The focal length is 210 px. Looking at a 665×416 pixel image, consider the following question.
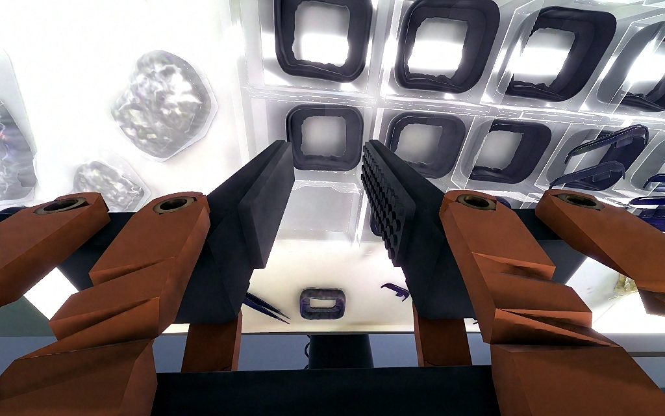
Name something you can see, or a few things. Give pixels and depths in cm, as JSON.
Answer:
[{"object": "clip", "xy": [627, 140], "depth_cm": 13.5}]

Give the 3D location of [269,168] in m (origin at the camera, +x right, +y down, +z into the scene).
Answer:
(-0.020, -0.013, 0.068)

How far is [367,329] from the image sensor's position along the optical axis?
29.4cm

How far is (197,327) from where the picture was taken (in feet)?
0.15

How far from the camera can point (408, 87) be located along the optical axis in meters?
0.13

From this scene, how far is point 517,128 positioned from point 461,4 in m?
0.09

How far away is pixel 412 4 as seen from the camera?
4.49 inches

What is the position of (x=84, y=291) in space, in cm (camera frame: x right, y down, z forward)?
(-2.5, 0.8, 2.1)

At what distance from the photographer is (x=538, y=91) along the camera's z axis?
0.13 metres

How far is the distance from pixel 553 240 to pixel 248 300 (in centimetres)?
26.5

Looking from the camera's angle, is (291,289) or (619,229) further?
(291,289)

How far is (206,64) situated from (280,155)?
0.362 ft

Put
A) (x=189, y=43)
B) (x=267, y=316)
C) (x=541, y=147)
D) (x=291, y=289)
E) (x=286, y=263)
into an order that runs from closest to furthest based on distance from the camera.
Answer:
(x=189, y=43)
(x=541, y=147)
(x=286, y=263)
(x=291, y=289)
(x=267, y=316)

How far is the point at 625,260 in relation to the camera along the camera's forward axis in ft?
0.09

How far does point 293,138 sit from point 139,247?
139mm

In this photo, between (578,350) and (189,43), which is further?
(189,43)

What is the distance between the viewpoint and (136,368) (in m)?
0.02

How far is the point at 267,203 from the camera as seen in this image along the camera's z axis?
0.06m
